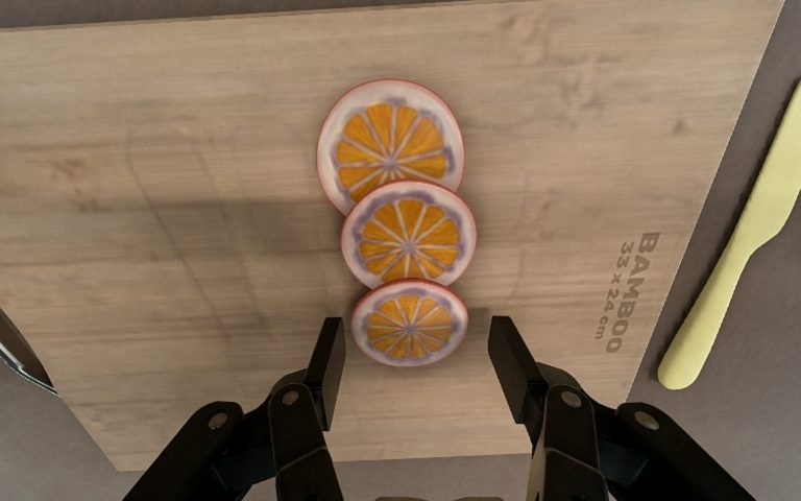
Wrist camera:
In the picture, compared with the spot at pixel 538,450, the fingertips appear higher.
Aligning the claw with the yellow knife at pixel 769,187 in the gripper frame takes 16 cm right and 6 cm up.
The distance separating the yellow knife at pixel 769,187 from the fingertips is 18 cm.
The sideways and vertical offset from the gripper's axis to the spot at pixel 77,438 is 24 cm left and 12 cm down.
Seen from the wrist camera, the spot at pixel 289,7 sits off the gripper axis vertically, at 13 cm up.
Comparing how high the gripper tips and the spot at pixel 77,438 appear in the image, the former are higher.
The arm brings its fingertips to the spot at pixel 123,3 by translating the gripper 11 cm left, 13 cm up and 2 cm forward.
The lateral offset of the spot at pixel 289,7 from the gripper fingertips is 5 cm left.
